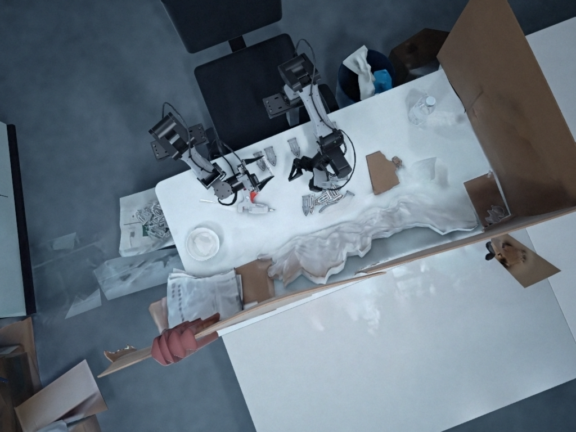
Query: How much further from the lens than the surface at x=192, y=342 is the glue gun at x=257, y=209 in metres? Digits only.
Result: 0.62
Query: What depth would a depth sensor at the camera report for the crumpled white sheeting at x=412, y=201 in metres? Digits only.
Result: 1.93
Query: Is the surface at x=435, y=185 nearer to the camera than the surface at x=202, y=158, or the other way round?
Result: surface at x=202, y=158
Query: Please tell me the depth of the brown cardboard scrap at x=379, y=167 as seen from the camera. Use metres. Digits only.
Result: 1.97
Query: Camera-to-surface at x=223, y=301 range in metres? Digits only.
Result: 1.91
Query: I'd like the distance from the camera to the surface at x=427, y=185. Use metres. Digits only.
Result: 1.96
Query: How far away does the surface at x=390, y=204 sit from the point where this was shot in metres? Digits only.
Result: 1.95
